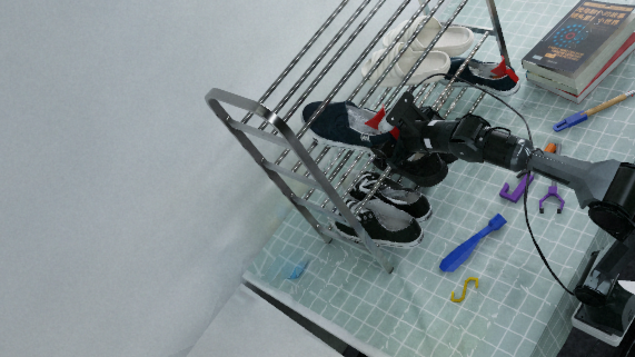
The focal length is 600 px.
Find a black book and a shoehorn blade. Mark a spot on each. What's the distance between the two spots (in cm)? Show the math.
Black book: pixel (599, 19), depth ≈ 157.9 cm
Shoehorn blade: pixel (448, 260), depth ≈ 144.5 cm
Gap across the image ≈ 75.0 cm
Depth gap = 157.9 − 144.5 = 13.4 cm
Distance = √(gap across the image² + depth gap²) = √(75.0² + 13.4²) = 76.2 cm
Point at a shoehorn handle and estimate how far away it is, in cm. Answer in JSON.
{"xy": [582, 113], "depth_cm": 153.8}
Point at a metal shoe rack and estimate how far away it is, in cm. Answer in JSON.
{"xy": [220, 112], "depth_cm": 122.7}
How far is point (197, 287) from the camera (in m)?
1.573
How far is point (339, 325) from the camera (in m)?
1.471
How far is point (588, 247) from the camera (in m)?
1.343
